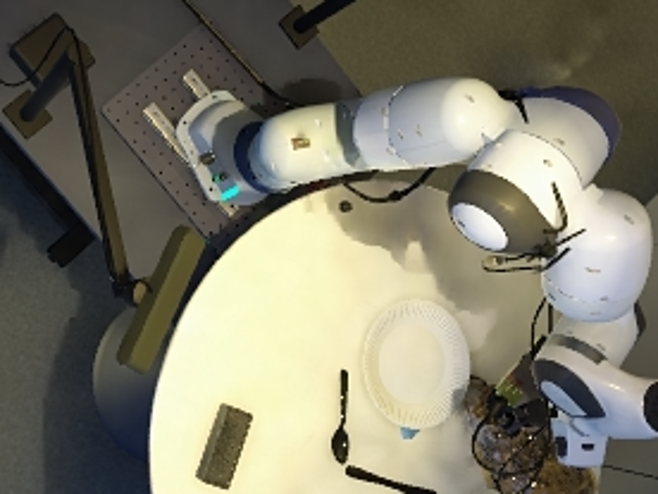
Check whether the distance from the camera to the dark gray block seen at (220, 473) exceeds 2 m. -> No
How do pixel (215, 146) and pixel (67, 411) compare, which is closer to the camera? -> pixel (215, 146)
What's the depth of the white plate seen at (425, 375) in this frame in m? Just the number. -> 1.50
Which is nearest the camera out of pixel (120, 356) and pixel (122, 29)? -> pixel (120, 356)
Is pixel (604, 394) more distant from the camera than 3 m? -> No
